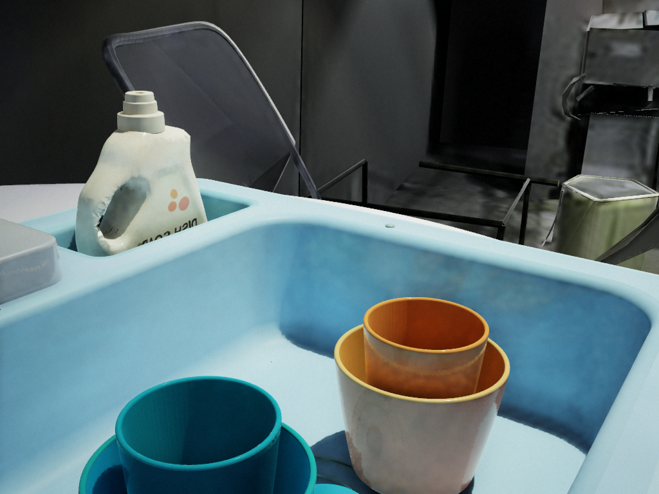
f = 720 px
Along the viewing direction, how far away is the point at (559, 368)?
=> 11 inches
Can you tell how far the point at (612, 344) is from the camera?
=> 10 inches
Camera distance of the point at (460, 300)?
=> 12 inches
How far is the point at (190, 294) from me, looking through this camera?
=> 11 inches
Find the real distance, not the image one, between the point at (147, 267) and the point at (612, 344).
=> 7 inches
quick q: the point at (119, 184) under 26 inches from the cam?
=> Yes
Range to the point at (147, 267)?
=> 11 inches
